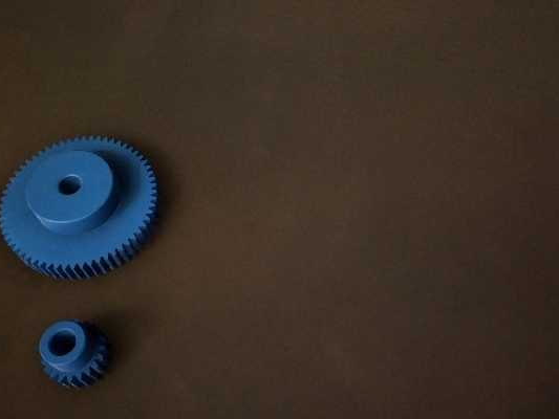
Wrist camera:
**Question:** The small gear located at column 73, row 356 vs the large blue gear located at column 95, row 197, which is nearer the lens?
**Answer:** The small gear

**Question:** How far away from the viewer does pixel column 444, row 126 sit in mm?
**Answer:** 254 millimetres

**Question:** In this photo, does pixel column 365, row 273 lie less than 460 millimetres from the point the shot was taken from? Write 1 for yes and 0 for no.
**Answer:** 1

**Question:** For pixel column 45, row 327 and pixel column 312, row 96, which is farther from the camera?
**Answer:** Pixel column 312, row 96

